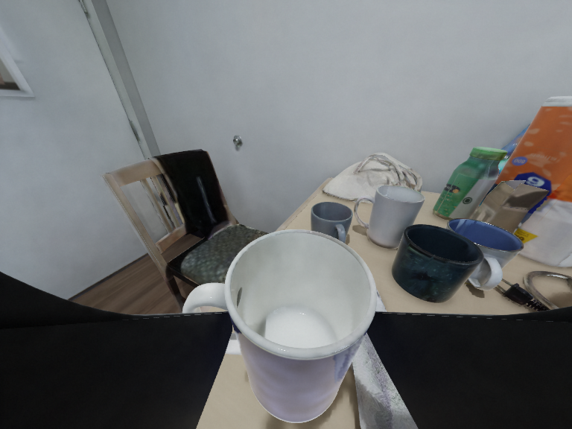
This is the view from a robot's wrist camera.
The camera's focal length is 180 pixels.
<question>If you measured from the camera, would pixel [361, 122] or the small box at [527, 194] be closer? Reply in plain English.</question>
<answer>The small box at [527, 194] is the nearer one.</answer>
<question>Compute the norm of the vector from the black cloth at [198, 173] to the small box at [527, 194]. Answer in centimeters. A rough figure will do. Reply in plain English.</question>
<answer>Roughly 108 cm in a straight line.</answer>
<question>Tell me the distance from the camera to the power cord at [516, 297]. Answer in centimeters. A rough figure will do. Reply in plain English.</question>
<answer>That's 29 cm.</answer>
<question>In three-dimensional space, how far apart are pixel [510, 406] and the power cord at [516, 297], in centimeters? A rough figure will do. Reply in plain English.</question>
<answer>It comes to 43 cm.</answer>
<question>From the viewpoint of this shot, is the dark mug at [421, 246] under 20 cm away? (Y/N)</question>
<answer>N</answer>
